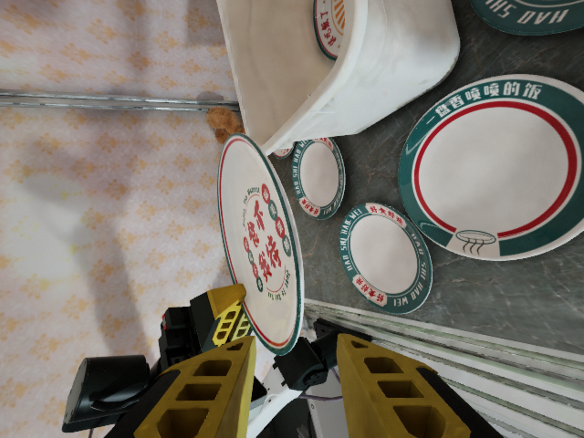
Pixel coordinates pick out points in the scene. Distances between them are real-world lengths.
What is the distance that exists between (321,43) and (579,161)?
0.37m

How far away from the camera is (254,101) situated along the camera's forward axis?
35.0 centimetres

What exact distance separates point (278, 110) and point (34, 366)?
77.2 cm

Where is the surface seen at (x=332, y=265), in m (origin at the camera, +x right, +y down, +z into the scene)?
(0.090, 0.103, 0.535)

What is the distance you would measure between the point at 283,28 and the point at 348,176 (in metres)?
0.26

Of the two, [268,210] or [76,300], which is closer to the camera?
[268,210]

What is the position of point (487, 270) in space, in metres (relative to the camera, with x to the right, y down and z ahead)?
(0.225, 0.059, 0.276)

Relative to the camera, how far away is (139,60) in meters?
0.61

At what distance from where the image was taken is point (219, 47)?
2.080ft

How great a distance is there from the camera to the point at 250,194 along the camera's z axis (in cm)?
21.7

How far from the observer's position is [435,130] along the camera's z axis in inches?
11.22

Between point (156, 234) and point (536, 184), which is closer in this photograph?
point (536, 184)

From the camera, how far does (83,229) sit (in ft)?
2.06

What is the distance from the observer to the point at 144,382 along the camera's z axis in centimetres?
27.2

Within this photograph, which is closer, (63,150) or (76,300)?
(76,300)

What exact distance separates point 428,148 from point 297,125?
17.5 centimetres

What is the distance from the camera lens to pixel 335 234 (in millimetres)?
506
